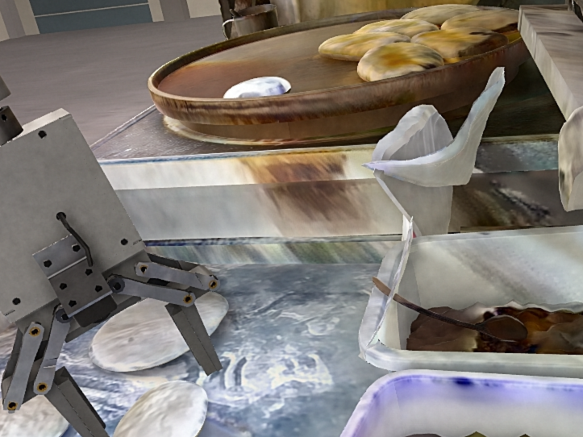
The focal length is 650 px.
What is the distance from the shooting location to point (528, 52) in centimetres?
84.1

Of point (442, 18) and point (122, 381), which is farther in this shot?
point (442, 18)

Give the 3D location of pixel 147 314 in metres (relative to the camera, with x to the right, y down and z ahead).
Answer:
(-0.158, 0.106, 0.729)

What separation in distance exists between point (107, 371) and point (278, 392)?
0.19 m

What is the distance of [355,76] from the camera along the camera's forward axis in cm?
86.3

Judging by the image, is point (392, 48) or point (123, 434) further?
point (392, 48)

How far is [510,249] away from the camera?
53.4 cm

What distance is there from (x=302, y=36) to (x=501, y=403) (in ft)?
3.10

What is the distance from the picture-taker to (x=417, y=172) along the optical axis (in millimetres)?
555

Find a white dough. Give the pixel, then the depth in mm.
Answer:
[146,422], 556 mm

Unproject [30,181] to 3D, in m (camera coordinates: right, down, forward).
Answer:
(-0.148, -0.021, 0.383)

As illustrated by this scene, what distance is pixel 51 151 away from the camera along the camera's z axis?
0.38 m

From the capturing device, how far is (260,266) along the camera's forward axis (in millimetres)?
812

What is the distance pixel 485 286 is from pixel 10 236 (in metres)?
0.37

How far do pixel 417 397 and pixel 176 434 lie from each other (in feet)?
0.77

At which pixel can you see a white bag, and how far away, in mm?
[423,159], 512 mm

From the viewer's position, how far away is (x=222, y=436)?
21.88 inches

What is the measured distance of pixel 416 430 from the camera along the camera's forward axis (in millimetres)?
406

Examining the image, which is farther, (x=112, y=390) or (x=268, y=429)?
(x=112, y=390)
